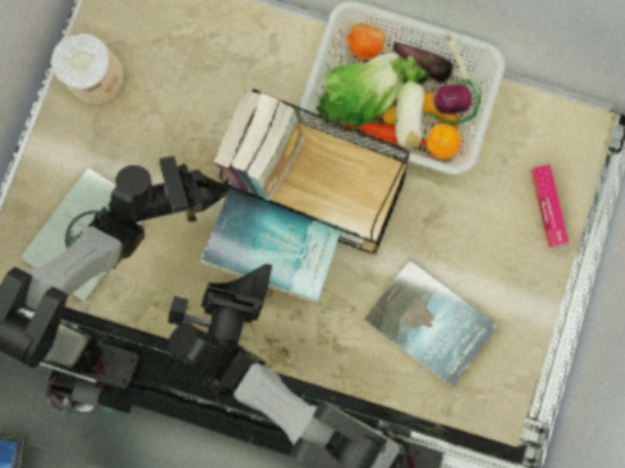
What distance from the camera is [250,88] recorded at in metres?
1.809

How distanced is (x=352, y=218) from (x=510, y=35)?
0.458m

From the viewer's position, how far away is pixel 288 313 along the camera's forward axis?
5.714 feet

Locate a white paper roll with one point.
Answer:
(105, 75)

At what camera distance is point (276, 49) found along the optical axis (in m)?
1.817

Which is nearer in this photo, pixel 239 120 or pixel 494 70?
pixel 239 120

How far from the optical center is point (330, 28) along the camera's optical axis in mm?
1705

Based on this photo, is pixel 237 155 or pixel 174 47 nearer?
pixel 237 155

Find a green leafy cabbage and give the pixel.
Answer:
(359, 104)

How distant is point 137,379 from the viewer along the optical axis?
5.695 feet

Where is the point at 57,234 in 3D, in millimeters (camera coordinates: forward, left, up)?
(1767, 489, -1)

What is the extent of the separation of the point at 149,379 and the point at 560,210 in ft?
2.827

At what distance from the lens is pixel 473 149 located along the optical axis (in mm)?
1658

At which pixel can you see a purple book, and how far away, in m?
[225, 149], 1.419 m

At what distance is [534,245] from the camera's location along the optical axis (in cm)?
173.3

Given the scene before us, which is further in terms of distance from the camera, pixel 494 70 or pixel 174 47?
pixel 174 47

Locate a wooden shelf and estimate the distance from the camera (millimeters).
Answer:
(326, 167), 1606 millimeters

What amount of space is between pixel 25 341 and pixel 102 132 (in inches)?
23.26

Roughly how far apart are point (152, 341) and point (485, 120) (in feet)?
2.539

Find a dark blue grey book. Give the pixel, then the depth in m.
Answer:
(411, 304), 1.708 m

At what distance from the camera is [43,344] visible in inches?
53.51

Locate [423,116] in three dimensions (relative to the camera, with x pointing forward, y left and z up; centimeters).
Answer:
(177.8, -22.5, 23.9)
